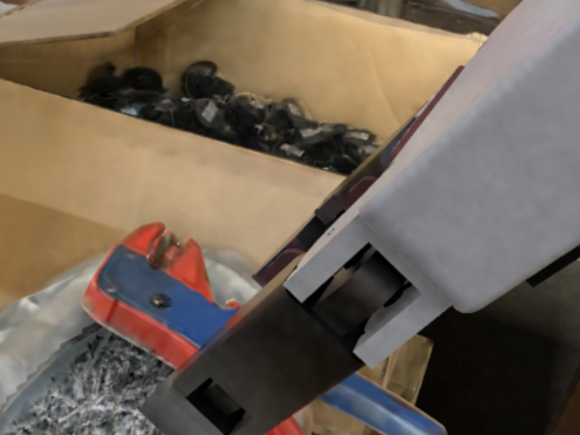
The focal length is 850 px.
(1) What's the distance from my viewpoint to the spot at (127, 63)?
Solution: 76.7 centimetres
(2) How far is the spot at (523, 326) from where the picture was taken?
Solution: 203.5 centimetres
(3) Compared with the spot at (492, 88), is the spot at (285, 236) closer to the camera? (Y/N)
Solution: N
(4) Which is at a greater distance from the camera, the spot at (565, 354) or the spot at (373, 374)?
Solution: the spot at (565, 354)
